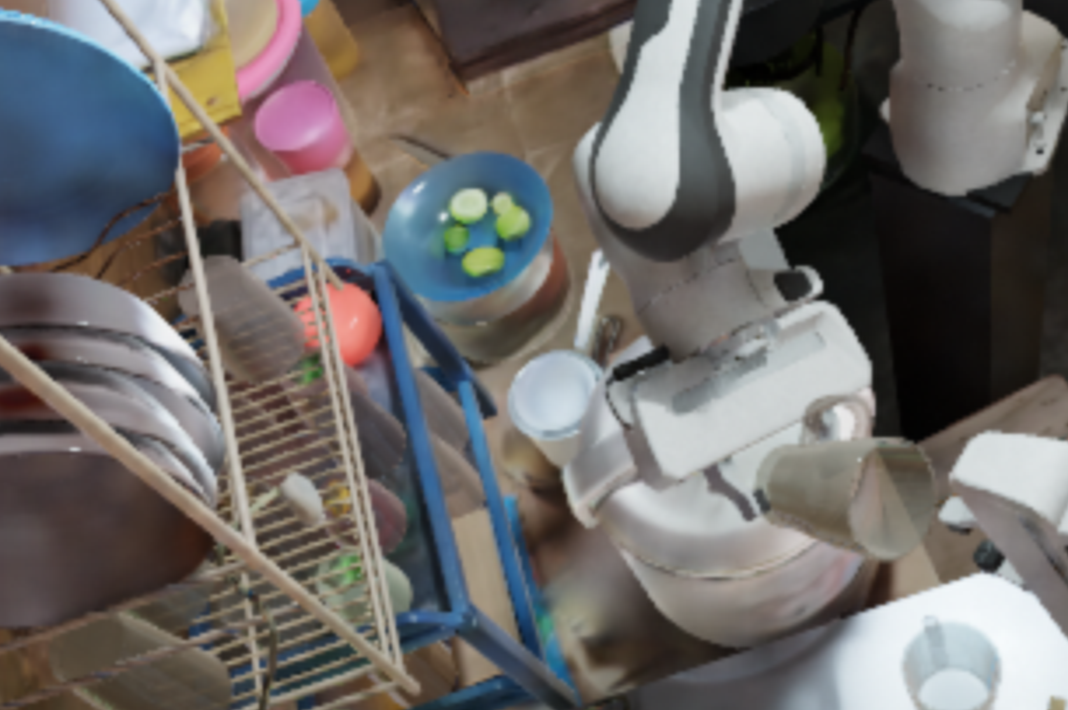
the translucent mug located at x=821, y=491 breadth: 108 mm
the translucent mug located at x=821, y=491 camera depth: 896 mm
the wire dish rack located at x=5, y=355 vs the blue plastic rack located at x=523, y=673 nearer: The wire dish rack
